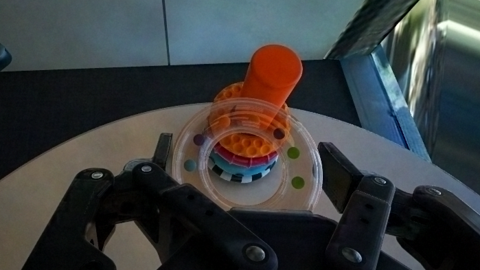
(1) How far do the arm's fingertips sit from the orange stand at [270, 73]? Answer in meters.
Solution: 0.07
